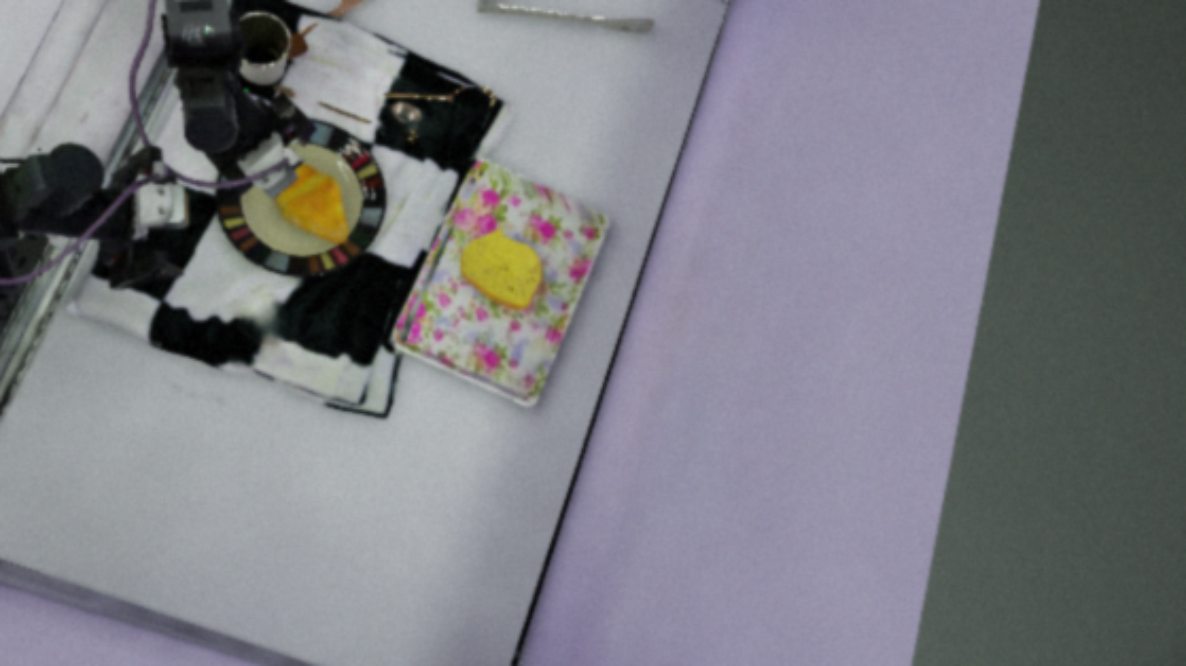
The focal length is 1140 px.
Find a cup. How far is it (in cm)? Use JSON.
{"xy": [276, 41], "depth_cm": 158.2}
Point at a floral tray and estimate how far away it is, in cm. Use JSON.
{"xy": [489, 327], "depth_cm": 158.1}
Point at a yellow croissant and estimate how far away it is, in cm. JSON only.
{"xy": [304, 200], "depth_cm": 150.7}
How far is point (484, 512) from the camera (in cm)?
151.8
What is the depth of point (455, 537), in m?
1.50
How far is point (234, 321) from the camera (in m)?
1.49
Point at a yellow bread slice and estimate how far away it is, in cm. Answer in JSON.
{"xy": [495, 259], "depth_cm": 157.8}
